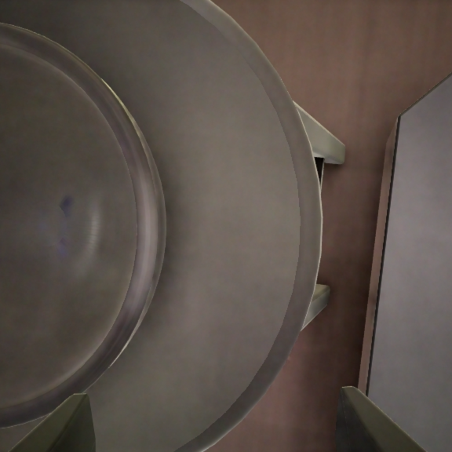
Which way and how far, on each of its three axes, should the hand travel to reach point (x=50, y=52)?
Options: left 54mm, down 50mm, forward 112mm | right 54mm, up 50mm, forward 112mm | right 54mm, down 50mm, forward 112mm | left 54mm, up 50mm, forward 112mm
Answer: left 54mm, up 50mm, forward 112mm
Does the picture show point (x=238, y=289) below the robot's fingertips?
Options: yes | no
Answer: no
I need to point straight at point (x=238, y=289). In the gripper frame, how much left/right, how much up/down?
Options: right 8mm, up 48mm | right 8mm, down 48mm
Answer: right 8mm, down 48mm
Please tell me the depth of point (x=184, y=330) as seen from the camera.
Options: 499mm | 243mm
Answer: 243mm
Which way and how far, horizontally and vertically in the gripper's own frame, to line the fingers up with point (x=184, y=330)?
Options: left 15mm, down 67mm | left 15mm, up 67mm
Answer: left 15mm, down 67mm
